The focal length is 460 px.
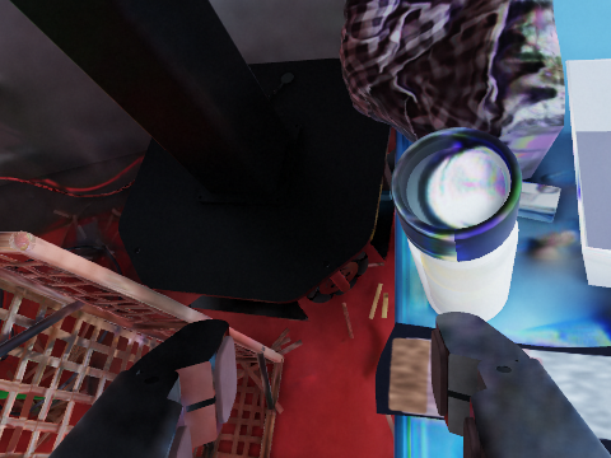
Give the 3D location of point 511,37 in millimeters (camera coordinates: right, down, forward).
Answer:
(163, -152, 350)

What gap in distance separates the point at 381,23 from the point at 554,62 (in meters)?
0.16

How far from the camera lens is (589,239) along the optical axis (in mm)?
407

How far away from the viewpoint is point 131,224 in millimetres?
926

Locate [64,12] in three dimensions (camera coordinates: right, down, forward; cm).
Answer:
(-25.8, -23.3, 51.7)

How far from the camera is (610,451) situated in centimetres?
32.1

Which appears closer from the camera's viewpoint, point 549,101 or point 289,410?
point 549,101

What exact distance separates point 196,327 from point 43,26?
19.57 inches

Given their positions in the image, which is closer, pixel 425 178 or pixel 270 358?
pixel 425 178

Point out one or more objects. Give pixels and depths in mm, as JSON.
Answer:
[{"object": "cylinder", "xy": [430, 192], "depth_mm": 278}]

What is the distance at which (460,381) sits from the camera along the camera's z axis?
6.62 inches

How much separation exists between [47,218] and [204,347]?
4.641 feet

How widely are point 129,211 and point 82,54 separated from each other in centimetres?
41.4

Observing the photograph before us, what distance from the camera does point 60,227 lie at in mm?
1377

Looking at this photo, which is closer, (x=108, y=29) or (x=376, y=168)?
(x=108, y=29)

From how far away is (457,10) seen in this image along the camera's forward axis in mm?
389

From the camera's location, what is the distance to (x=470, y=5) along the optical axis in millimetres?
383

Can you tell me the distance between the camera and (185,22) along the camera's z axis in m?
0.58
